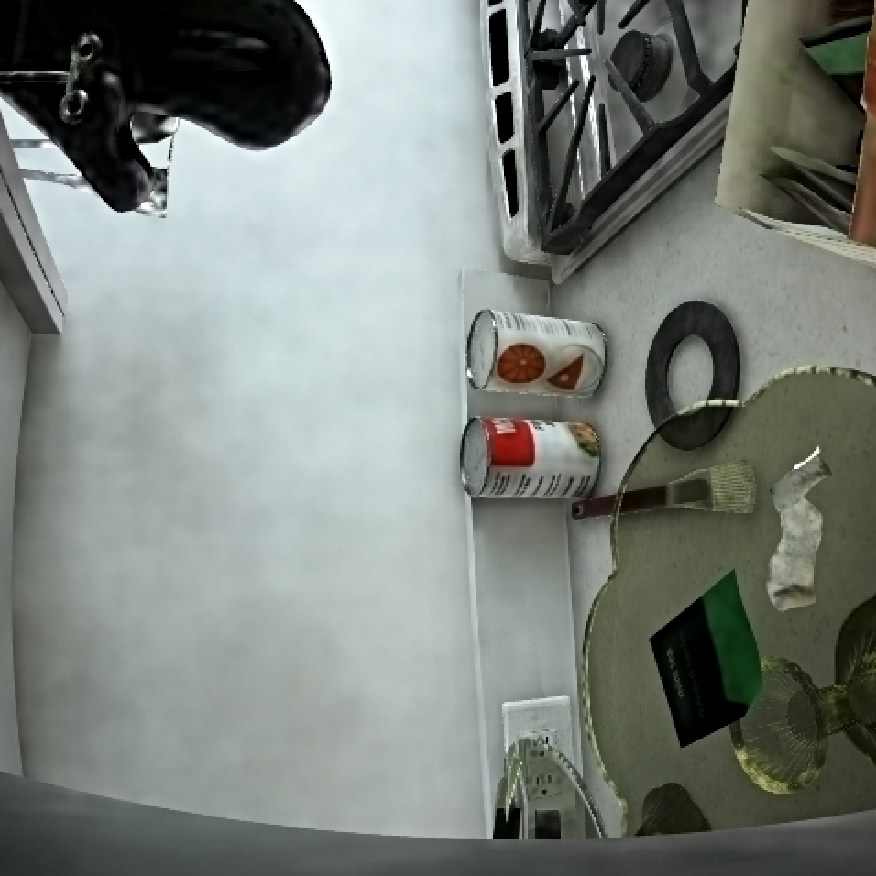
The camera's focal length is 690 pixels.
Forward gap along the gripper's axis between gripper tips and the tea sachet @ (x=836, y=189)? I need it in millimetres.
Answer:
About 95 millimetres
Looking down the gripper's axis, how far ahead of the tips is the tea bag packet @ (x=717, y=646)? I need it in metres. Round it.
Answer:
About 0.13 metres
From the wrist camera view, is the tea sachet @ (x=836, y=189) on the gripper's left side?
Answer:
No
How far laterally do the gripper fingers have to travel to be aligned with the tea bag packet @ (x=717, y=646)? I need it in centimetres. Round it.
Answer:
Right: 9 centimetres
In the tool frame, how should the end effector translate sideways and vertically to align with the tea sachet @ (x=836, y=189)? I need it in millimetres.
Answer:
Right: 139 millimetres; up: 231 millimetres
